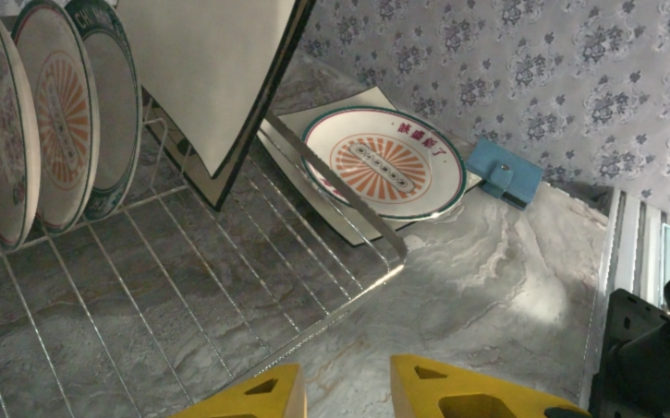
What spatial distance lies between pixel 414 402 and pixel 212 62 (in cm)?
31.5

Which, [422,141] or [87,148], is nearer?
[87,148]

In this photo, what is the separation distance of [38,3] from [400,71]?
50.1cm

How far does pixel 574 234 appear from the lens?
50.4 centimetres

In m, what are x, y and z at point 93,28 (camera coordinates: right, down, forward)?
(-0.198, -0.149, 0.336)

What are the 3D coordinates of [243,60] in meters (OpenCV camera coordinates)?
(-0.066, -0.108, 0.294)

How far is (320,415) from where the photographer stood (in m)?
0.31

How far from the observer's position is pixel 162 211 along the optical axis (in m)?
0.41

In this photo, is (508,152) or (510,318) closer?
(510,318)

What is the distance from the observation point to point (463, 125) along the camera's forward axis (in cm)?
66.7

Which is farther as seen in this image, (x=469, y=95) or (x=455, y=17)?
(x=469, y=95)

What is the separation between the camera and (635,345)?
0.35 m

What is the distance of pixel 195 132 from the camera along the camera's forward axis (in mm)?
331

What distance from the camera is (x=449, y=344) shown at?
37.1 cm

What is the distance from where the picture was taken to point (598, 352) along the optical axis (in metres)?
0.41

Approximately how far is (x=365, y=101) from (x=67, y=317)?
42.6 centimetres

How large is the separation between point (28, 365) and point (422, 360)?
13.06 inches
